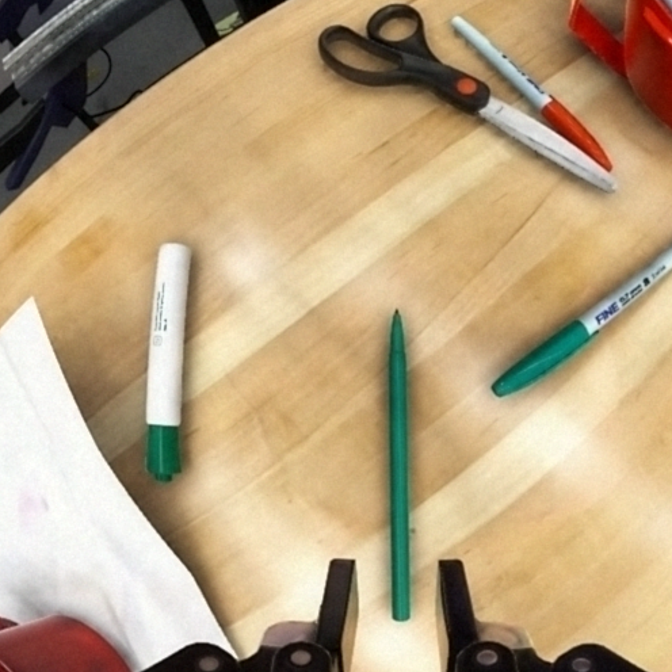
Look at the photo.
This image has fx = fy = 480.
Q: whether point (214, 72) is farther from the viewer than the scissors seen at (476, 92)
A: yes
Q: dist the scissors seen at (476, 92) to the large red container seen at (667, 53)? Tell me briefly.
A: My estimate is 106 millimetres.
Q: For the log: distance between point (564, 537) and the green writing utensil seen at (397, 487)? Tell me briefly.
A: 82 millimetres
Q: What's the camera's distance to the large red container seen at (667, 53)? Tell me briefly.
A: Estimated at 161 millimetres.
